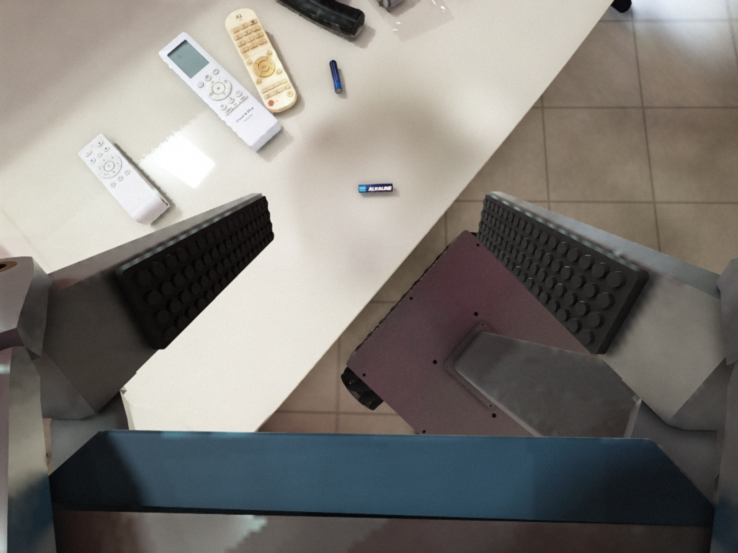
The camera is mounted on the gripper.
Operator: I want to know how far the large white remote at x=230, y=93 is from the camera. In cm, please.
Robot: About 33.1 cm
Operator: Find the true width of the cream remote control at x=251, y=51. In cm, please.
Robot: About 4.4 cm
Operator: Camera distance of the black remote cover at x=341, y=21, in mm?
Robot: About 359 mm
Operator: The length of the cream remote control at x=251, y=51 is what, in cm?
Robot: About 14.9 cm
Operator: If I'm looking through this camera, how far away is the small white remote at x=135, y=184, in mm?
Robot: About 319 mm
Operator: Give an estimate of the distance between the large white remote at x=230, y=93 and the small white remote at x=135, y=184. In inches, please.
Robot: About 6.5 in
